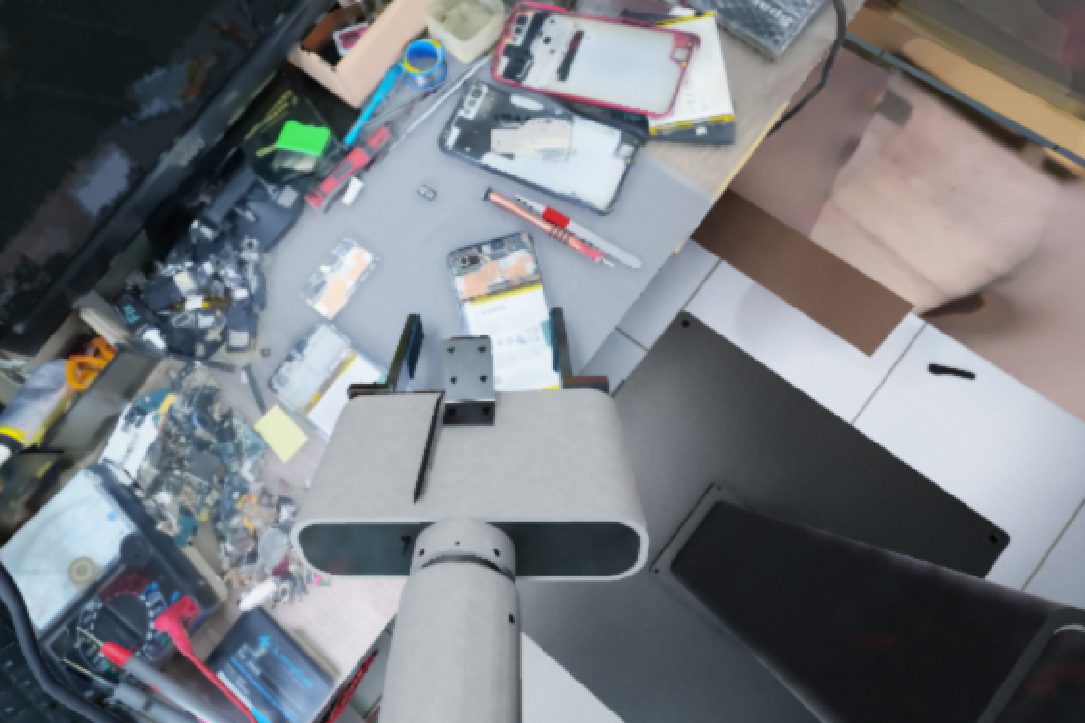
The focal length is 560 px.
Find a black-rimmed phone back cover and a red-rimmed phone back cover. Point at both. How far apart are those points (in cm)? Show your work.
Black-rimmed phone back cover: pixel (592, 153), depth: about 46.2 cm
Red-rimmed phone back cover: pixel (633, 70), depth: about 46.3 cm
Gap across the image: about 7.7 cm
Depth gap = 46.3 - 46.2 = 0.1 cm
Distance = sqrt(gap across the image^2 + depth gap^2) = sqrt(7.7^2 + 0.1^2) = 7.7 cm
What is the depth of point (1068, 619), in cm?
29.3
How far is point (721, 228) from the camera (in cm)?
121.0
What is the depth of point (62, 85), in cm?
33.2
